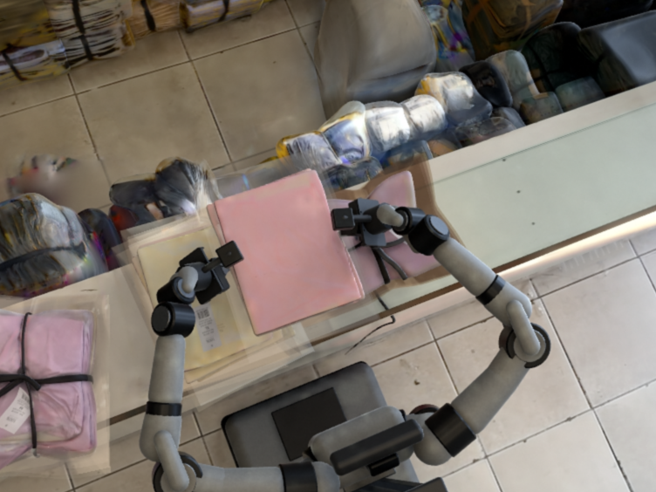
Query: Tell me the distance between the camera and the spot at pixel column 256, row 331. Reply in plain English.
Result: The image puts the spot at pixel column 256, row 331 at a depth of 164 centimeters.
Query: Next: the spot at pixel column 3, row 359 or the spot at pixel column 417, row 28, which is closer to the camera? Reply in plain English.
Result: Between the spot at pixel column 3, row 359 and the spot at pixel column 417, row 28, the lens is nearest to the spot at pixel column 3, row 359.
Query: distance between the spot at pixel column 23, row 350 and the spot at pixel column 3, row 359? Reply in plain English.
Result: Going straight from the spot at pixel column 23, row 350 to the spot at pixel column 3, row 359 covers 4 centimeters.
